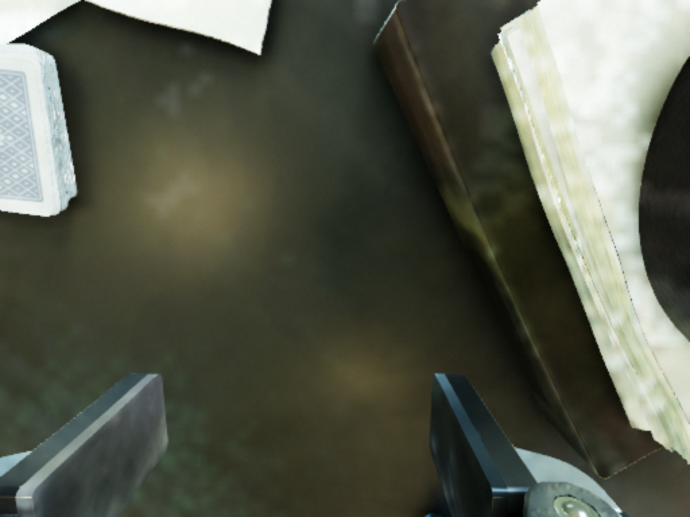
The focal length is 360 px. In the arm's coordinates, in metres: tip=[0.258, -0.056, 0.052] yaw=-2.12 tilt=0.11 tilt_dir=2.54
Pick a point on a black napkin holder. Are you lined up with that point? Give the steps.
Black napkin holder: pixel (419, 46)
Where the gripper would land: (323, 284)
Error right in the picture ≈ 0.036 m
Error up in the picture ≈ 0.098 m
Picture right, in the arm's axes = (cos(yaw), sin(yaw)) = (cos(-2.12), sin(-2.12)) = (-0.522, -0.853)
Picture up, in the arm's axes = (-sin(yaw), cos(yaw)) = (0.853, -0.522)
Move = error right × picture right + error up × picture up = 0.036 × (-0.522, -0.853) + 0.098 × (0.853, -0.522) = (0.065, -0.082) m
Goal = tip + move = (0.258, -0.056) + (0.065, -0.082) = (0.323, -0.138) m
Distance to move = √(0.065² + (-0.082)²) = 0.105 m
Lined up (within 0.02 m)? 0.105 ≥ 0.02, so no
